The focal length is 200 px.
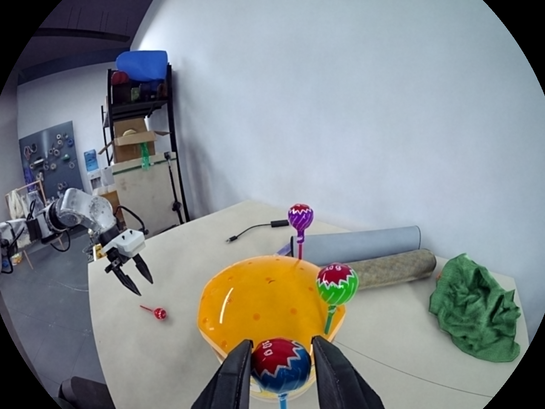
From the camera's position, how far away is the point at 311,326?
0.138 m

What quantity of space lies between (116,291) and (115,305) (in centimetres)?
5.6

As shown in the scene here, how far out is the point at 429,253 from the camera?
400mm

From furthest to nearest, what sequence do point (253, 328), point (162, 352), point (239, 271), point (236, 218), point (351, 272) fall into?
point (236, 218)
point (162, 352)
point (239, 271)
point (253, 328)
point (351, 272)

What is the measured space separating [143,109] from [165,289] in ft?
5.081

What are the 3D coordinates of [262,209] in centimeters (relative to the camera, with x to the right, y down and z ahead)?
(-4.4, 2.1, 88.3)

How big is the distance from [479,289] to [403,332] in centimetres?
22.9

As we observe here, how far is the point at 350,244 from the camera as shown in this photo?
0.466m

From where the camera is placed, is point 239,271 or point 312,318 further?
point 239,271

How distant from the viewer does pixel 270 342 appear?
70mm

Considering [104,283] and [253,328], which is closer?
[253,328]

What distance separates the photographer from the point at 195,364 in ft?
0.847

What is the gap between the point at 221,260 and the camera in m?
0.552

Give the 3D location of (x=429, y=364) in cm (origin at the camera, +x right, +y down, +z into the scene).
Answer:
(28.0, 28.5, 20.0)

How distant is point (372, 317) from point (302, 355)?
1.236ft

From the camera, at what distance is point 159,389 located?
7.78 inches

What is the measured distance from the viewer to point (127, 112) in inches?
47.77
